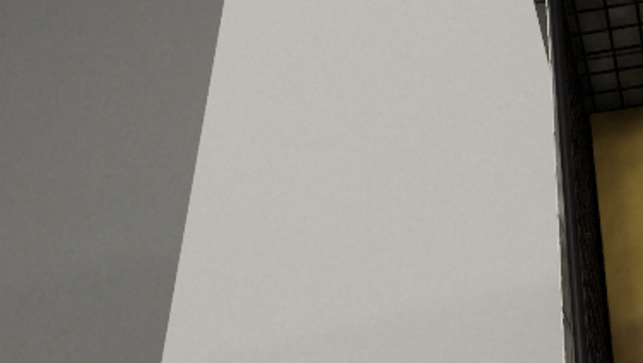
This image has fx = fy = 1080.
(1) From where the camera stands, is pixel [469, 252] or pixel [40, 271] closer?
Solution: Pixel [469, 252], it seems.
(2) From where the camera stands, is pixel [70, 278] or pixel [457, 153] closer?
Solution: Pixel [457, 153], it seems.
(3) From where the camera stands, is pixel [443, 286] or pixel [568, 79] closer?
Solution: Pixel [568, 79], it seems.
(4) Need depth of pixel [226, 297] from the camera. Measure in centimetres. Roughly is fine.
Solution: About 77cm.
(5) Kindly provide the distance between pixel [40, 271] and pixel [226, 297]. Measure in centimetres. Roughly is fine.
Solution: roughly 123cm
